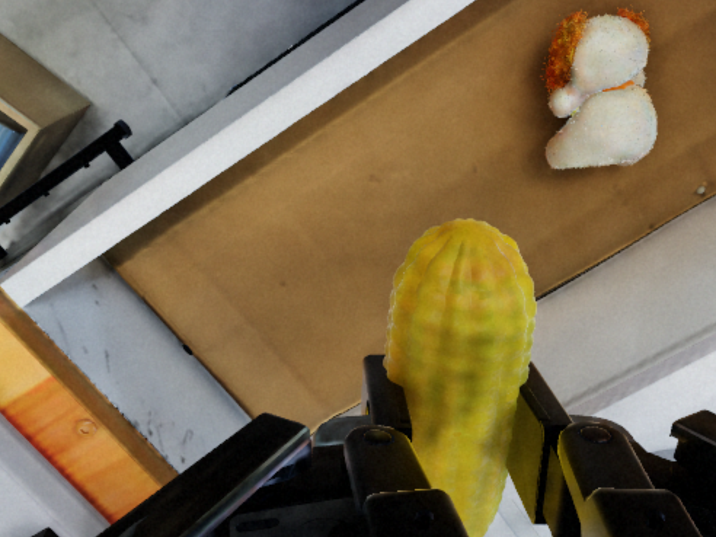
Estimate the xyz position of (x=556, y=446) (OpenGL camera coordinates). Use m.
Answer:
(0.037, -0.033, -0.131)

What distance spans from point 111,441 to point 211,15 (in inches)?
22.78

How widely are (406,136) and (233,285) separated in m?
0.109

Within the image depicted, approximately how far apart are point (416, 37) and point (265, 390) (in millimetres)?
203

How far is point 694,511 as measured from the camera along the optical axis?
11.6cm

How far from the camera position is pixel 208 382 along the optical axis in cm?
34.9

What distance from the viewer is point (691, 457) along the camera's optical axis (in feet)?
0.381

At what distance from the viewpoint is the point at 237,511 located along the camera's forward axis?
11.0 cm

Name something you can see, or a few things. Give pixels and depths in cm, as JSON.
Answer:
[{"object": "small white toy", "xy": [616, 54], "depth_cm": 26.6}]

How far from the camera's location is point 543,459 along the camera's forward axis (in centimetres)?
13.4

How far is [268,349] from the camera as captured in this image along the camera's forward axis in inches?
13.89

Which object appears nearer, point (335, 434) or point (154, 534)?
point (154, 534)

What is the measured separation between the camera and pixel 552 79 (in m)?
0.281

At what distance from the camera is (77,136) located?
0.779 m

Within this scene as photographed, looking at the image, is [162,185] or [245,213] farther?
[245,213]

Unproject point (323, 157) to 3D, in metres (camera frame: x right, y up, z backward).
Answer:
(-0.015, 0.049, -0.313)

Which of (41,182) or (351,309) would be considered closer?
(351,309)

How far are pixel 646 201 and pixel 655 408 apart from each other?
113 millimetres
